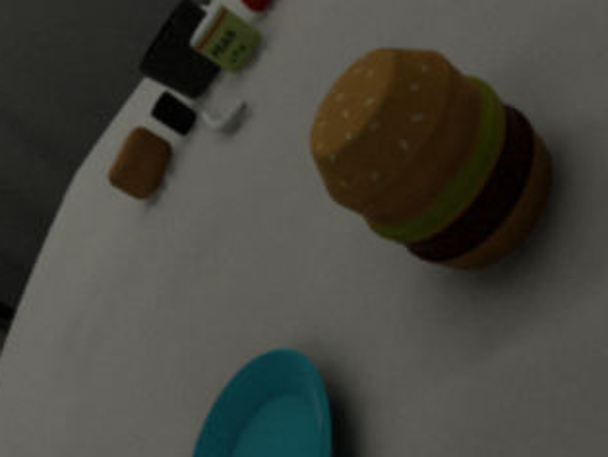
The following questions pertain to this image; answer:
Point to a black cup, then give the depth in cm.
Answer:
(184, 121), 59.0 cm

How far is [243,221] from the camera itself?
1.186ft

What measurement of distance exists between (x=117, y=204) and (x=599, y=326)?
695mm

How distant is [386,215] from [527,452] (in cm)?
7.0

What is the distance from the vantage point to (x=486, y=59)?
227 mm

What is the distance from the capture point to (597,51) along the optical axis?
0.577 feet

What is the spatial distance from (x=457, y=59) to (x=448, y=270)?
0.329 feet

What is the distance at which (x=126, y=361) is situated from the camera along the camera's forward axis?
1.417 ft

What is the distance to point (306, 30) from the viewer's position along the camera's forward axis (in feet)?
1.45

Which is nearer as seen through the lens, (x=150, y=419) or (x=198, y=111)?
(x=150, y=419)

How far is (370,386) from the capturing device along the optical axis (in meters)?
0.20

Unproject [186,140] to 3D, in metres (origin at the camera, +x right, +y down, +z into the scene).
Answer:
(-0.113, -0.083, 0.591)

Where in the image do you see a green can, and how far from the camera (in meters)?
(219, 31), 0.514 meters

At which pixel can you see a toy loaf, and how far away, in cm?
(136,175), 57.2 cm

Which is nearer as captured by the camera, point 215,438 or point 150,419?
point 215,438

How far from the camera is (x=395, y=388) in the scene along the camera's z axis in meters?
0.19

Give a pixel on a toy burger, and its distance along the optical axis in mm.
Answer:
[432, 161], 148 mm

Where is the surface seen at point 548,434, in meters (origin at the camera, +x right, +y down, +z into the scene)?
(0.056, 0.050, 0.134)

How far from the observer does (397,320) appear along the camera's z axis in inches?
7.96

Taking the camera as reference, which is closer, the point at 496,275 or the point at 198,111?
the point at 496,275

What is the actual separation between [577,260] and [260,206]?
0.22 m
